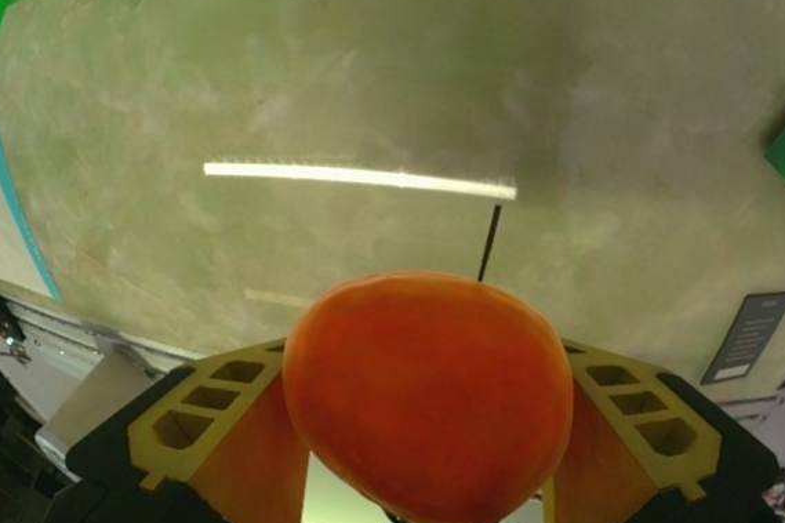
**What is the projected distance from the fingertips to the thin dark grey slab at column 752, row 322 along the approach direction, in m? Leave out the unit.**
0.052

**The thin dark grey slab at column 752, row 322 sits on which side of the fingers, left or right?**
right

